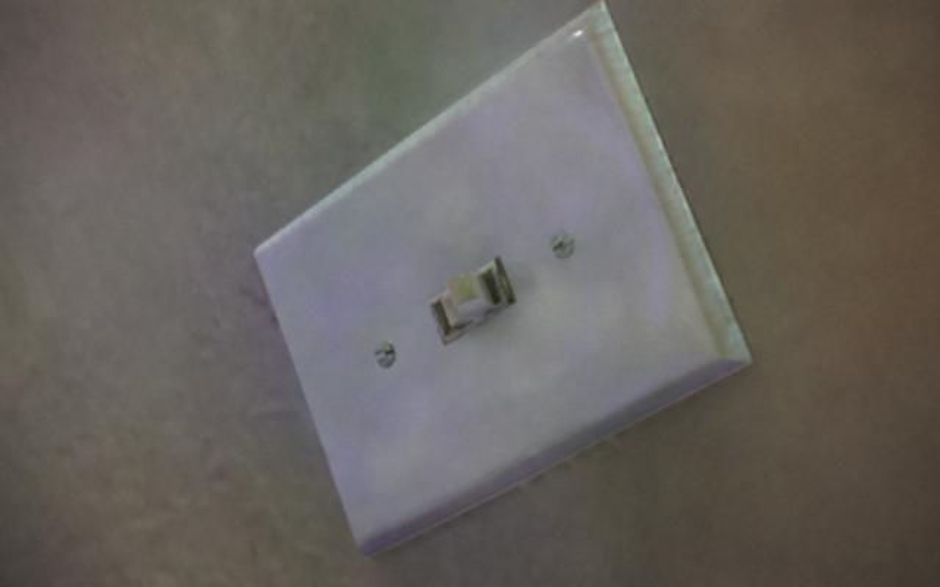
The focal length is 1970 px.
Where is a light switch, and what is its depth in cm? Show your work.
Location: (504, 402)
Endpoints: (411, 135), (571, 456)
Apparent size = √((571 − 411)² + (456 − 135)²) = 359 px
True size ≈ 8.0 cm
Depth = focal length × true size ÷ apparent size = 1970 × 8.0 ÷ 359 = 43.9 cm
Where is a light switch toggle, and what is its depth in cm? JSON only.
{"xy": [478, 295], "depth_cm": 41.6}
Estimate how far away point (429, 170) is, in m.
0.436
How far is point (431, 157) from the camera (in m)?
0.435
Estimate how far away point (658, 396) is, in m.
0.398
